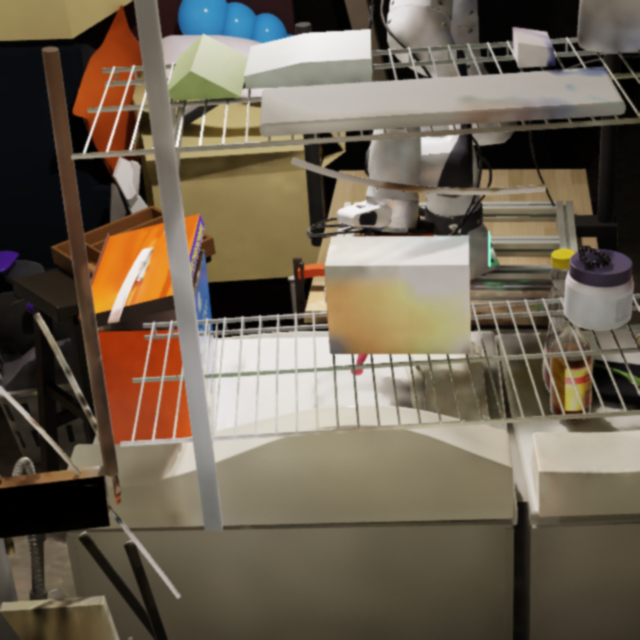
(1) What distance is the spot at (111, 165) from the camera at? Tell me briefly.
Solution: Around 12.7 ft.
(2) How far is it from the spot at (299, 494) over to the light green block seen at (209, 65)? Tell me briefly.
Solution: Best guess: 2.2 ft.
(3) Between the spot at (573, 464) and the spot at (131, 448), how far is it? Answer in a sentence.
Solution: My estimate is 2.2 ft.
